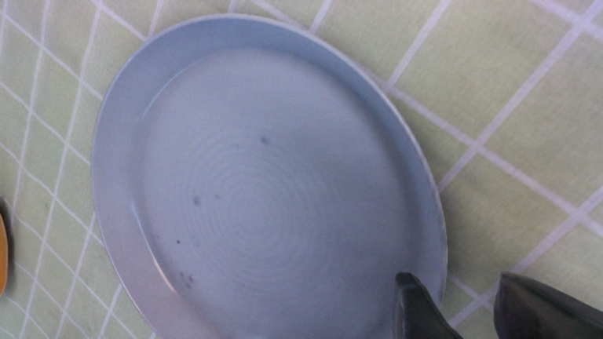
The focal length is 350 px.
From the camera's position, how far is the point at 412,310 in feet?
0.28

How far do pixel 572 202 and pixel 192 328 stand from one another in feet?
0.65

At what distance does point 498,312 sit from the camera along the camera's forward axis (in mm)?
109

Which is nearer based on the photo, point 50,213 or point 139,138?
point 139,138

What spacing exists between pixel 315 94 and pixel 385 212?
0.188ft

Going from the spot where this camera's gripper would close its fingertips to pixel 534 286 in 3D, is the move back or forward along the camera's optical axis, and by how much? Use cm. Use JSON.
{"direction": "back", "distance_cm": 1.7}

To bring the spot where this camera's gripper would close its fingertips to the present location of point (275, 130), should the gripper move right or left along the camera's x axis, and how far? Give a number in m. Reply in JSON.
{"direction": "left", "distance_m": 0.061}

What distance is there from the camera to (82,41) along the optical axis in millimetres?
203

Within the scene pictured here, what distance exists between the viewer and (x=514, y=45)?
117mm

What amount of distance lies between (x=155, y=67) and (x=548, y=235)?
0.587ft

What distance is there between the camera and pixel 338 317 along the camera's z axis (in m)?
0.17

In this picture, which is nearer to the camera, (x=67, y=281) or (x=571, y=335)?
(x=571, y=335)

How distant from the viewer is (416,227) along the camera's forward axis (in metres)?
0.14

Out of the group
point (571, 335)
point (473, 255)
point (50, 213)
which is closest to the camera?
point (571, 335)

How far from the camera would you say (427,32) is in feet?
0.42

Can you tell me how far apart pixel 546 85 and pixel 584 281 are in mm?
70

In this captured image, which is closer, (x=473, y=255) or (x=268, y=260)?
(x=473, y=255)

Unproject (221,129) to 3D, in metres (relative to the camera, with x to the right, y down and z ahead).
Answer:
(-0.039, -0.019, 0.173)

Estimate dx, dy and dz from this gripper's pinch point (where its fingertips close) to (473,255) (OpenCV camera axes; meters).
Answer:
(0.018, -0.008, 0.024)

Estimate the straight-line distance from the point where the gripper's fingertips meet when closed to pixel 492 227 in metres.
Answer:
0.04

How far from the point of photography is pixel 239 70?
16.1 centimetres

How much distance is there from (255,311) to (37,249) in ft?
0.68

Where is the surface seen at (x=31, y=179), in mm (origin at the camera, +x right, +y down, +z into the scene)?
(-199, 7, 259)

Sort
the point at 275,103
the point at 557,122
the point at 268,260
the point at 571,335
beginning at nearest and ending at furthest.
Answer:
the point at 571,335
the point at 557,122
the point at 275,103
the point at 268,260

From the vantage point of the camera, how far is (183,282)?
212 mm

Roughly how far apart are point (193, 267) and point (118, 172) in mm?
69

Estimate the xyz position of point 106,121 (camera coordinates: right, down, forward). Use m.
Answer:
(-0.101, -0.025, 0.183)
